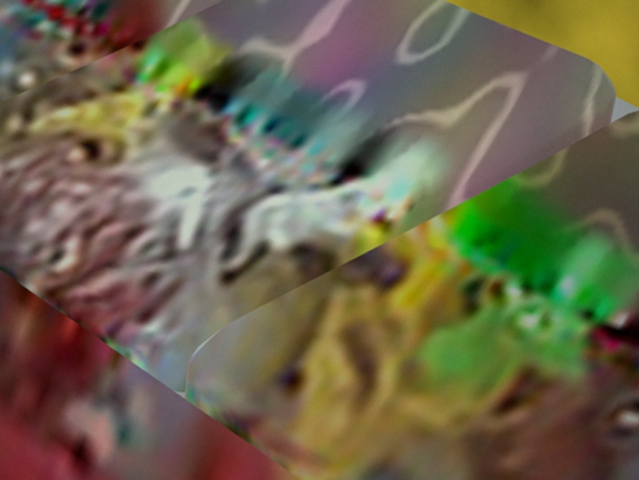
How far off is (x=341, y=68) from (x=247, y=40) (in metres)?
0.028

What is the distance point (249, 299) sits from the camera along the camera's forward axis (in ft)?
1.696

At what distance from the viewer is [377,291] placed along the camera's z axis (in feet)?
1.649

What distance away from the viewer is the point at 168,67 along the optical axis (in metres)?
0.563

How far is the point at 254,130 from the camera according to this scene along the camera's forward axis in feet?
1.780

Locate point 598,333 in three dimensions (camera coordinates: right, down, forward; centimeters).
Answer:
(5.3, 1.8, 48.1)

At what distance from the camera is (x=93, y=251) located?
54.1 centimetres

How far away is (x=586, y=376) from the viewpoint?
477mm

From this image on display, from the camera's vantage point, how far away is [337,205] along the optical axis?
52.0 cm

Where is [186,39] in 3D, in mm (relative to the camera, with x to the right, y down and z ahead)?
(-30, -45, 565)

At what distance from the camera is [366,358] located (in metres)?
0.495

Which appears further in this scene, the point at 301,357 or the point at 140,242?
the point at 140,242

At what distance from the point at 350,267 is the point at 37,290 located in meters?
0.078

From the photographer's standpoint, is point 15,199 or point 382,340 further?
point 15,199

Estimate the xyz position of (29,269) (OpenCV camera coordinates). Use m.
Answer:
(-0.063, 0.006, 0.547)

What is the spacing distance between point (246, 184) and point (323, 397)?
0.199 feet

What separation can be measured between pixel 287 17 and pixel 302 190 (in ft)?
0.164

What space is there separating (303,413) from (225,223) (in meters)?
0.054

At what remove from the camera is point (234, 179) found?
21.12 inches

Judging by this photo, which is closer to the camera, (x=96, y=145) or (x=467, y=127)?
(x=467, y=127)
